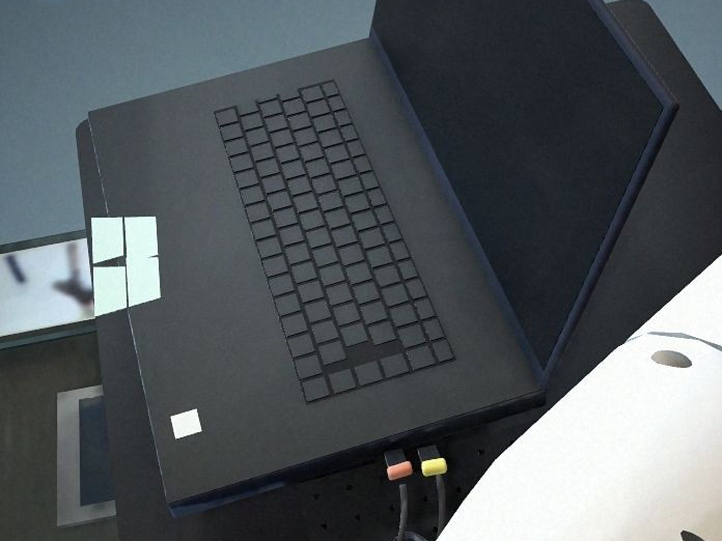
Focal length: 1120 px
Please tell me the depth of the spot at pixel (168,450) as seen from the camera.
around 739 millimeters

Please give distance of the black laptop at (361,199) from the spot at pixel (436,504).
around 237 millimeters

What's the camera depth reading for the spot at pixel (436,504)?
around 810 millimeters

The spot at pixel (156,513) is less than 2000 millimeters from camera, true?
yes

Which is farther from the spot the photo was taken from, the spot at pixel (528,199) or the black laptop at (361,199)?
the black laptop at (361,199)

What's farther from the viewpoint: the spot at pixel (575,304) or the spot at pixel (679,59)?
the spot at pixel (679,59)

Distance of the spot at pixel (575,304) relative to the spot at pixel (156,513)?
around 356 millimeters

